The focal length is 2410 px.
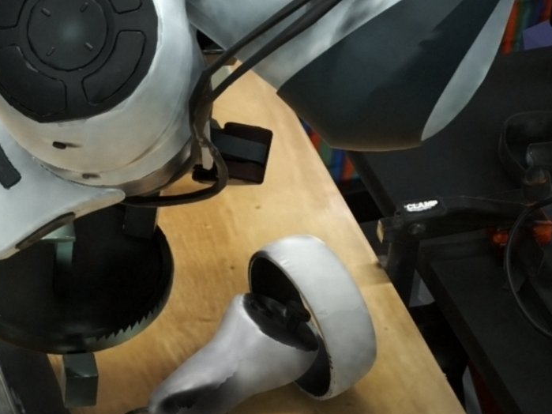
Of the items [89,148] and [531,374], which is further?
[531,374]

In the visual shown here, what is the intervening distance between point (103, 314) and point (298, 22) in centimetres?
32.1

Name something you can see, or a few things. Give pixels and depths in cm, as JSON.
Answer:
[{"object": "hand controller", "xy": [244, 358], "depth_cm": 131.9}]

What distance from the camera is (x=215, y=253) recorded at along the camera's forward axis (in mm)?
1444

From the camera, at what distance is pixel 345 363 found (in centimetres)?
130.3

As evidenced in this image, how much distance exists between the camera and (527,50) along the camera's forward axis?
5.298 feet

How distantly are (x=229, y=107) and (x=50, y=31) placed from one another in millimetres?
643

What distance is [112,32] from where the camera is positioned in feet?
2.98

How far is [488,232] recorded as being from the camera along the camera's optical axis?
144.7cm

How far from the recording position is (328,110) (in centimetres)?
95.7

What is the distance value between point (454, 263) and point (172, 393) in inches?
8.87

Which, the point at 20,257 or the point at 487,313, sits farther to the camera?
the point at 487,313

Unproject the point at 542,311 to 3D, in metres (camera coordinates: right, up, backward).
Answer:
(0.156, -0.061, -1.410)

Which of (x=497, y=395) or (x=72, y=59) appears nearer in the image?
(x=72, y=59)

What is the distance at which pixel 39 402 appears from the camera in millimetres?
1312

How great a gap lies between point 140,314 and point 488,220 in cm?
30.0

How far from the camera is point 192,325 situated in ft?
4.57

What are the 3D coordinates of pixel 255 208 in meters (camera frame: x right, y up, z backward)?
(-0.013, -0.001, -1.479)
